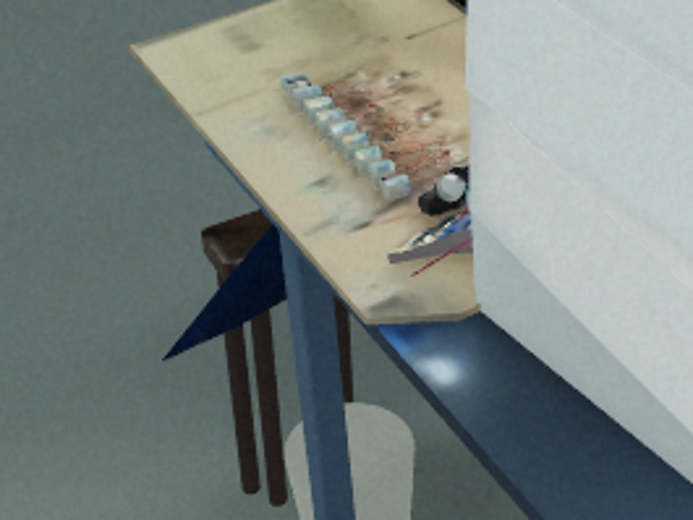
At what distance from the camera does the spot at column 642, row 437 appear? ~1.45 meters
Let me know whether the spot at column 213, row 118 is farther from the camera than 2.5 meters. No
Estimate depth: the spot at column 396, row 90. ~1.86 meters
